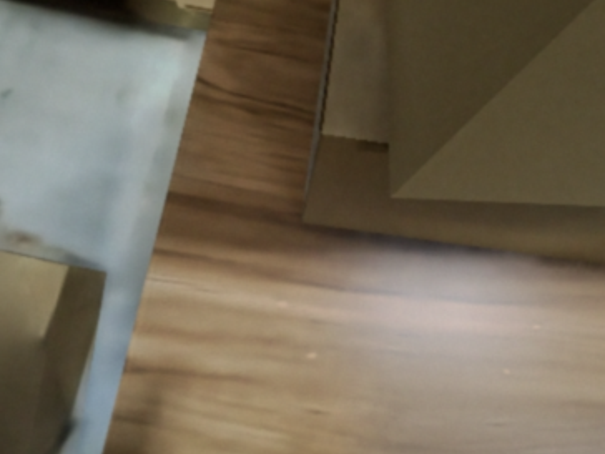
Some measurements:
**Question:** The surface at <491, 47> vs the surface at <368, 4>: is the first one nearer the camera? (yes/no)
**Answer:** Yes.

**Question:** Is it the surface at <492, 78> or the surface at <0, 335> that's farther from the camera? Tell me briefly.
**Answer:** The surface at <0, 335>, it's more distant.

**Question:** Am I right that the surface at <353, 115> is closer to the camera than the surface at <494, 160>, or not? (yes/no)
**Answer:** No.

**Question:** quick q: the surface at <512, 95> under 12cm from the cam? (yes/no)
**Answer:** Yes.

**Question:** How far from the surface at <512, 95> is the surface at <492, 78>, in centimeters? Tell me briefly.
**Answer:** About 0.6cm.

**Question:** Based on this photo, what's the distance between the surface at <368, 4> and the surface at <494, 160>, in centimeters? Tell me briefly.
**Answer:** ~12.3cm

